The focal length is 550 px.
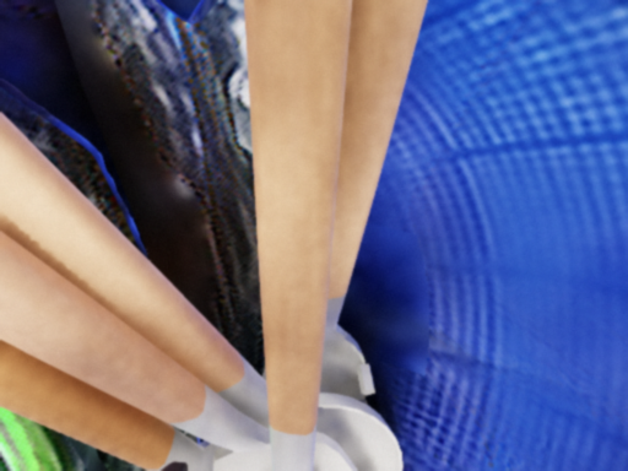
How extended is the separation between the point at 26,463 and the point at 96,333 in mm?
96

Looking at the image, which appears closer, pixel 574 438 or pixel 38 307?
pixel 38 307

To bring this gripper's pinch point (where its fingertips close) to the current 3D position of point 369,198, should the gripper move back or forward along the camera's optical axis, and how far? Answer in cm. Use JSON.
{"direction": "forward", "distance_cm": 3.3}

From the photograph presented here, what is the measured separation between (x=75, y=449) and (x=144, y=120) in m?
0.11

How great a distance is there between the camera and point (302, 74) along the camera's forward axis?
91 millimetres

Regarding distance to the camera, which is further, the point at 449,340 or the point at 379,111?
the point at 449,340

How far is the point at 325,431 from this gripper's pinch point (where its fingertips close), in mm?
134

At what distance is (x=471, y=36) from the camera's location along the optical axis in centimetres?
15.6

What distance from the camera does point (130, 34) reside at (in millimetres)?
154

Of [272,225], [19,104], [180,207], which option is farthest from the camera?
[180,207]

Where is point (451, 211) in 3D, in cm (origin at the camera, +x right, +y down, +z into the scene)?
(5.4, -0.9, 21.6)

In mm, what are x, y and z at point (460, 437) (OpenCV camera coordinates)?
(63, 86, 237)

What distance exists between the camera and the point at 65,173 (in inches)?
6.63

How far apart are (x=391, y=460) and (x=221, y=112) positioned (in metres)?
0.16

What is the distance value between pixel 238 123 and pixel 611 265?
0.418 ft

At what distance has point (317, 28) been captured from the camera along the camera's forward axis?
0.283 ft

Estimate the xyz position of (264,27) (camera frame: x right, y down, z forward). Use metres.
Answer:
(-0.008, -0.033, 0.088)

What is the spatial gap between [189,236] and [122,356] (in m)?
0.07

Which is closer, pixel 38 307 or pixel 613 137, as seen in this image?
pixel 38 307

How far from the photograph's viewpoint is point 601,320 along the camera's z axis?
0.620 ft

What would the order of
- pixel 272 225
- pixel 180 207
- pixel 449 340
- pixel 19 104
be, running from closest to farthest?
pixel 272 225 < pixel 19 104 < pixel 180 207 < pixel 449 340

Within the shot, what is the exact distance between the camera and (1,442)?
0.17 m

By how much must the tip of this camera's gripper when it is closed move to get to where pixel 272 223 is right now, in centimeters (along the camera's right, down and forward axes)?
(-0.7, -5.3, 0.4)

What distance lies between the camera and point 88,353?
0.11 meters

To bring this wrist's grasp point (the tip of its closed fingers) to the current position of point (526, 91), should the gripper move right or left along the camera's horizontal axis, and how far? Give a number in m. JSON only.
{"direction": "right", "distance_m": 0.063}

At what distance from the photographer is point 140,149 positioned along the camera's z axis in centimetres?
17.5

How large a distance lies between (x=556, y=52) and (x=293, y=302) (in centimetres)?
9.6
